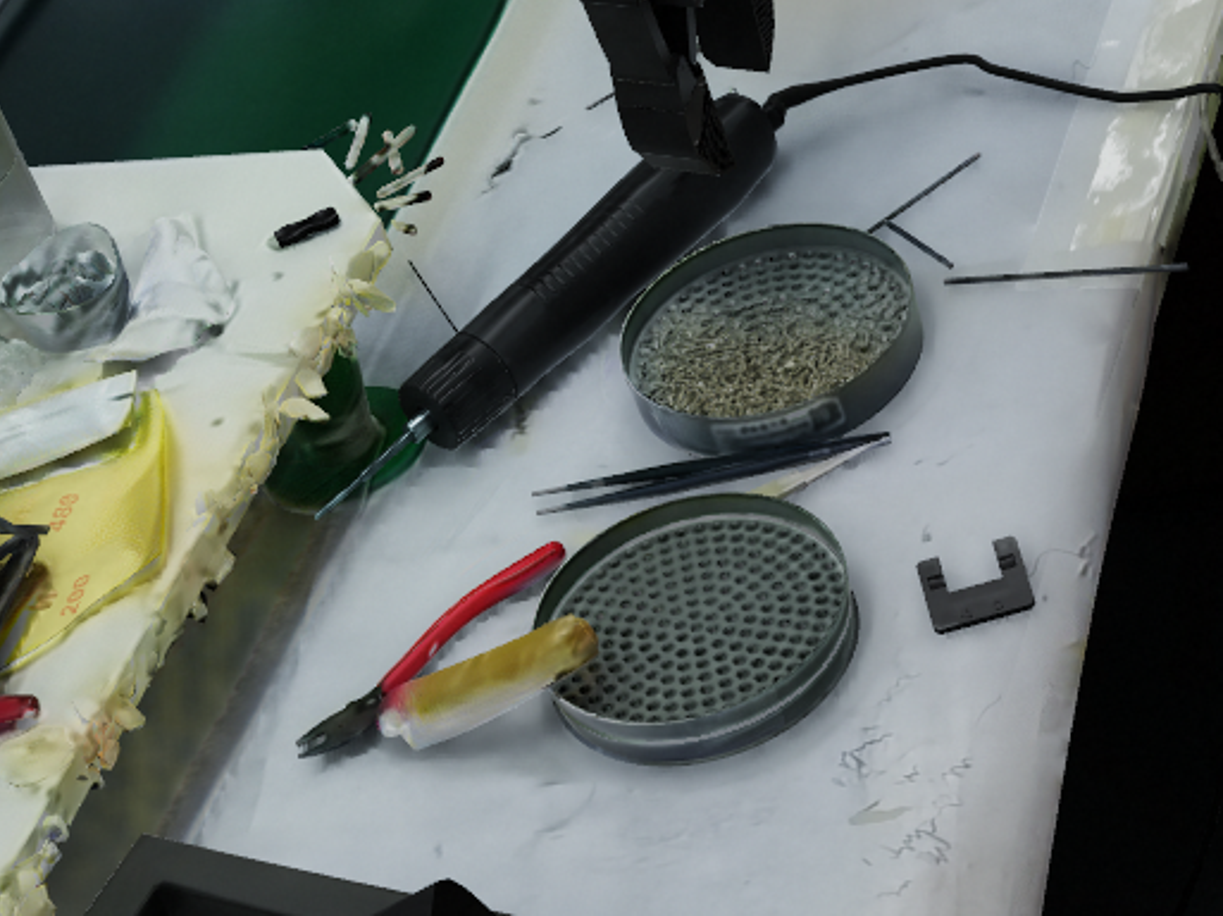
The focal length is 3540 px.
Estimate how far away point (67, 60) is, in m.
1.721
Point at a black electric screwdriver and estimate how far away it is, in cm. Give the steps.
Location: (537, 299)
Edges: (515, 279), (576, 348)
Size in pixels = sqrt((576 - 515)^2 + (348 - 279)^2) = 92 px
Real size ≈ 3.6 cm
Depth = focal length * real size / size in pixels = 3540 * 3.6 / 92 = 138.5 cm
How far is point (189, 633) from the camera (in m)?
1.352
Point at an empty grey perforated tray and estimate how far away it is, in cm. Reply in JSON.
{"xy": [761, 623], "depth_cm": 124.1}
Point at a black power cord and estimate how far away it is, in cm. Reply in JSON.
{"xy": [785, 101], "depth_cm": 146.1}
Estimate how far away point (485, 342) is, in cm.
137.6
